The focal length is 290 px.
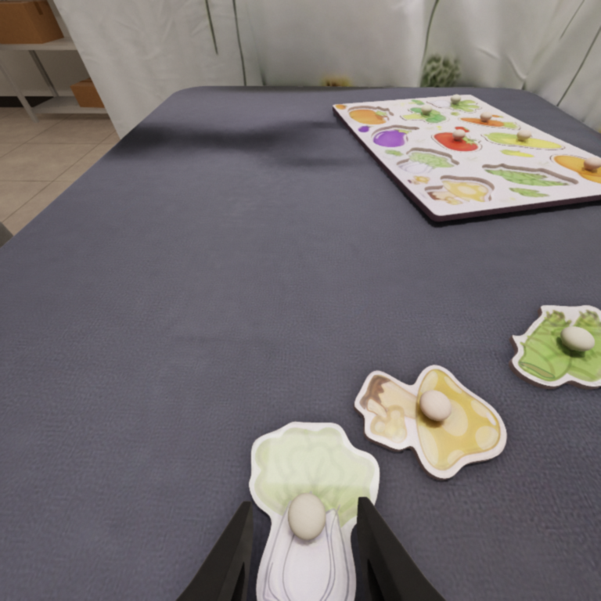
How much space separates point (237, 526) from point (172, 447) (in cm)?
6.2

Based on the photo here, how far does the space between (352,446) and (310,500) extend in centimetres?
3.0

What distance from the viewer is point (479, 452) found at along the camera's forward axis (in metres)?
0.124

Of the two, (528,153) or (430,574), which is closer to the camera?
(430,574)

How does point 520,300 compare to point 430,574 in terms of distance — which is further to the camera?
point 520,300

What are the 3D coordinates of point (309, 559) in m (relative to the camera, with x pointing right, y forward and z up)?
(0.003, 0.102, -0.092)

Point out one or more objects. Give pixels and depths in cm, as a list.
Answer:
- white vegetable puzzle board [510,190]: 25.5 cm

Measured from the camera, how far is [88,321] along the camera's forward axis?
0.578ft

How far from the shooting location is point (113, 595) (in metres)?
0.099

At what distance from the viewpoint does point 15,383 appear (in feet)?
0.492

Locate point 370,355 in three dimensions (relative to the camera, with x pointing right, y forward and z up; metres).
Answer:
(0.039, 0.159, -0.031)

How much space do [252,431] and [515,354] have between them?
145mm

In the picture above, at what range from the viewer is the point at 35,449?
0.129 m

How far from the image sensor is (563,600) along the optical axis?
0.097m

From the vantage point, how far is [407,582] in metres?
0.060

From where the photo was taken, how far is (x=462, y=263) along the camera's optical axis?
0.208 metres

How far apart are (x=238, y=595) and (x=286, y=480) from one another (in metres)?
0.041

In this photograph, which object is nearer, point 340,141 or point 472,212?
point 472,212
